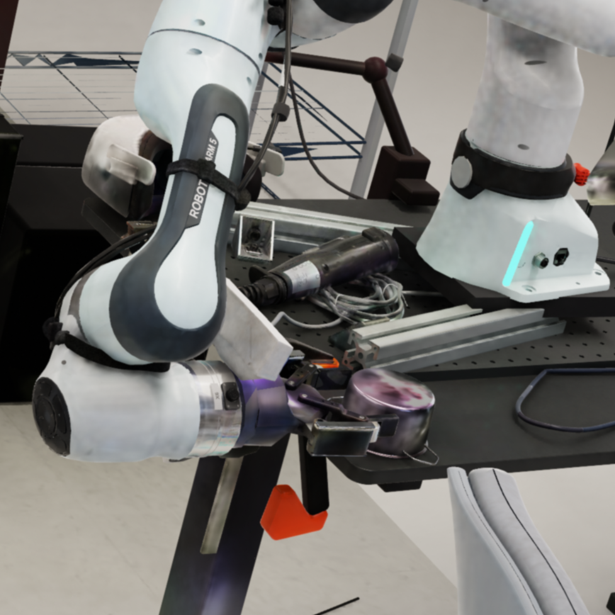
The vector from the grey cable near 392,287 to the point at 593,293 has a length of 24 cm.
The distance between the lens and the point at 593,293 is 251 cm.
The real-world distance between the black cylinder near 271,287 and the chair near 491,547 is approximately 99 cm.
